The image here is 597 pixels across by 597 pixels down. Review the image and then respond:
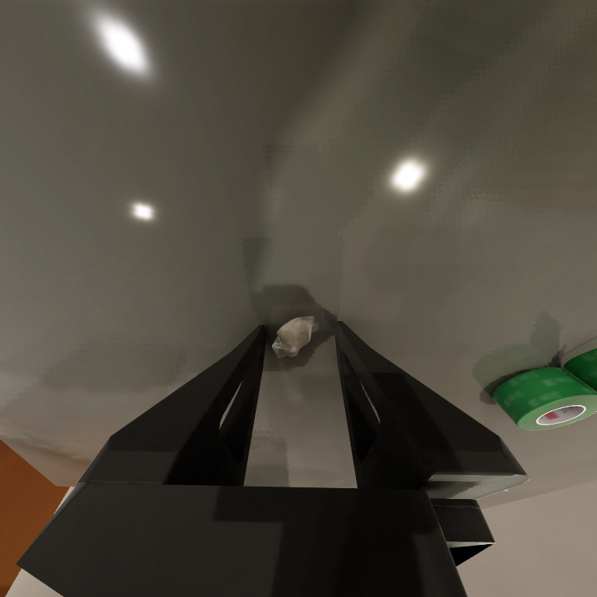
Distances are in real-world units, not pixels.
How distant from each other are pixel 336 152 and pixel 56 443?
372 millimetres

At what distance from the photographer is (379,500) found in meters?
0.03

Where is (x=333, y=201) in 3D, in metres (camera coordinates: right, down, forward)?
(0.015, -0.041, 0.079)

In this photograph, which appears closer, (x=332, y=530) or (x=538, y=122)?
(x=332, y=530)

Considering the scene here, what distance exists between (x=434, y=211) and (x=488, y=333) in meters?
0.10

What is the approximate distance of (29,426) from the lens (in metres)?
0.18

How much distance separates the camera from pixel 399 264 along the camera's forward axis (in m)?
0.10

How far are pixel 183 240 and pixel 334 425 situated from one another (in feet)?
0.69

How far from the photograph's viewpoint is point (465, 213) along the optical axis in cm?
8.2

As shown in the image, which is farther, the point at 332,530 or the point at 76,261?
the point at 76,261

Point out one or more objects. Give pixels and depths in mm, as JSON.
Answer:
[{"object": "green tape roll", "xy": [536, 411], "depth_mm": 136}]

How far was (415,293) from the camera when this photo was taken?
105mm

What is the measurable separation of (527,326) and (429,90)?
150mm

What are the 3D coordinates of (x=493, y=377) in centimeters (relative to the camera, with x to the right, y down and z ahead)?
(15.9, 6.5, 15.2)

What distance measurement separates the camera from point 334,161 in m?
0.07

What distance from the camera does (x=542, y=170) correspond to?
0.07m

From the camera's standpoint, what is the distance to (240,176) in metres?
0.07

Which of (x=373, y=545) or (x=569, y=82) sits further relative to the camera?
(x=569, y=82)
